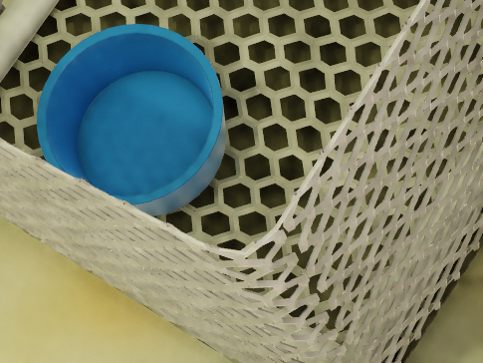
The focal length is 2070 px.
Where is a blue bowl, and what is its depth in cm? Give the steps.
Position in the image: (171, 145)
Edges: (53, 68), (223, 154)
Size in pixels = sqrt((223 - 53)^2 + (154 - 68)^2) = 191 px
Real size: about 11.7 cm
Distance = focal length * real size / size in pixels = 2070 * 11.7 / 191 = 126.8 cm
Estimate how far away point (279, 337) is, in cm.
103.7
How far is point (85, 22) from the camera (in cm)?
136.5
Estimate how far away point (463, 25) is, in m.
0.971
